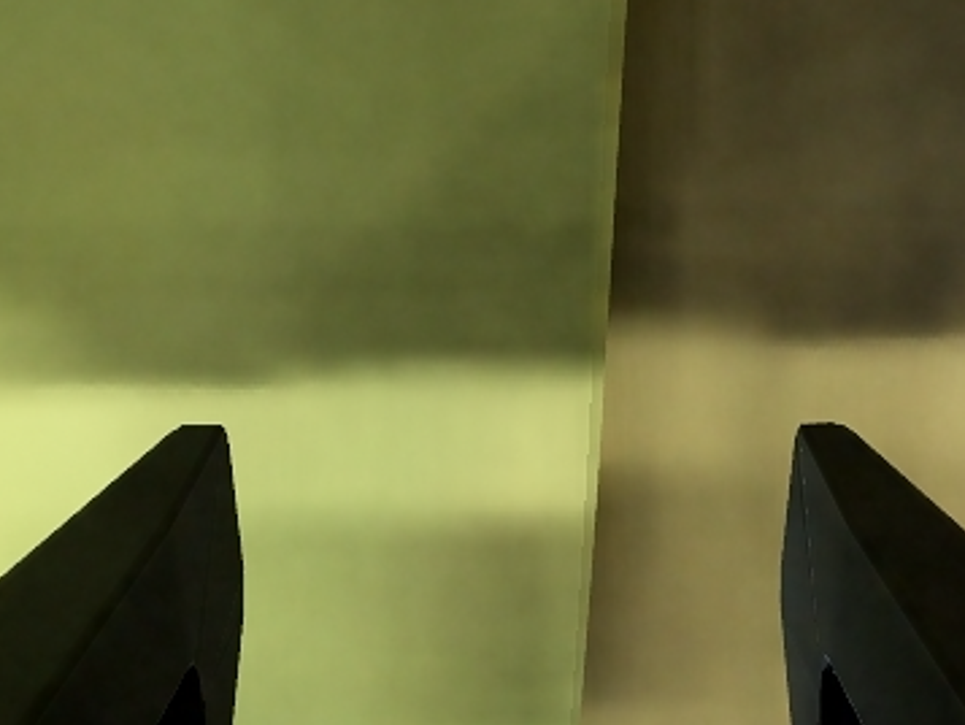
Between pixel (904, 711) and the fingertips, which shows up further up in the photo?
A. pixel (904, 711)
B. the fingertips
B
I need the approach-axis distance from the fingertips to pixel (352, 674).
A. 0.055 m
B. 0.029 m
B
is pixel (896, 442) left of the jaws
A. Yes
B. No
B
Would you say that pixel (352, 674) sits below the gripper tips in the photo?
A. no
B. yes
B
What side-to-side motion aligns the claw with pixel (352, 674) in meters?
left: 0.015 m
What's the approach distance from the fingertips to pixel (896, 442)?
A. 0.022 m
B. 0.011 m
A
